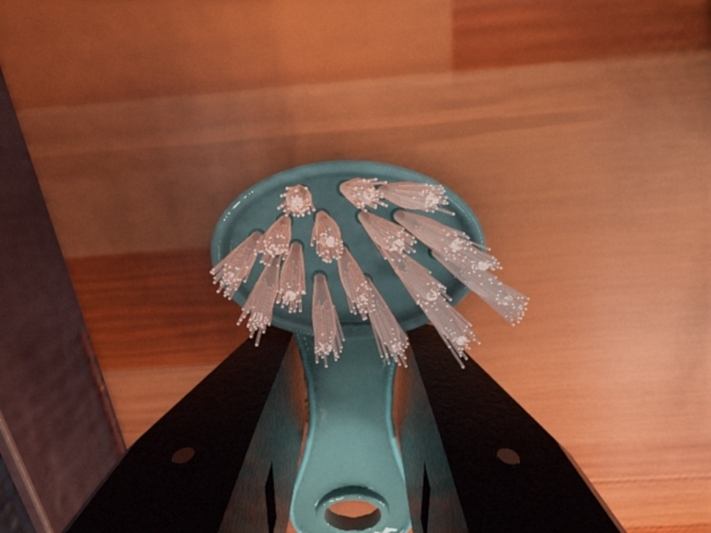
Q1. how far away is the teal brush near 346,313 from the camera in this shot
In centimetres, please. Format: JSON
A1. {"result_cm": 6.3}

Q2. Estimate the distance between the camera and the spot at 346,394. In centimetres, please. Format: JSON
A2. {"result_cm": 7.1}

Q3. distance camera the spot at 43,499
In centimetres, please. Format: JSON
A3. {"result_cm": 7.8}

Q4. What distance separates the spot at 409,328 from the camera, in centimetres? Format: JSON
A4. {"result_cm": 6.1}

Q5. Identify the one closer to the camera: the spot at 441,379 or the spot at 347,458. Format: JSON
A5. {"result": "spot at 441,379"}

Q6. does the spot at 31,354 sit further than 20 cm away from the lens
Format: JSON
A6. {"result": false}

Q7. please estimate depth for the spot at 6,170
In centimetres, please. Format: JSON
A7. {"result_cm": 7.6}

